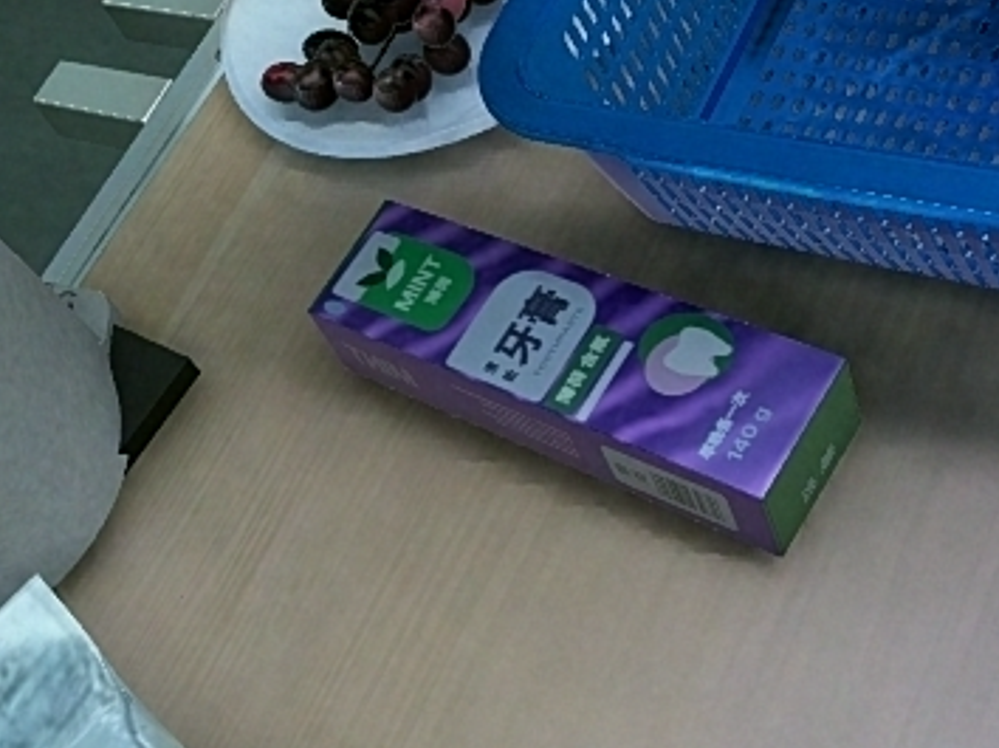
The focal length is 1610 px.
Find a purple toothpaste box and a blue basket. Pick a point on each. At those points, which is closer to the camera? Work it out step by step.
Purple toothpaste box: at (630, 359), depth ≈ 52.7 cm
Blue basket: at (763, 167), depth ≈ 47.0 cm
Comparison: 47.0 < 52.7
Answer: blue basket
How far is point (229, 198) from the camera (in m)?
0.698
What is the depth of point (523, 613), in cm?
53.7
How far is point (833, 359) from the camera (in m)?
0.501
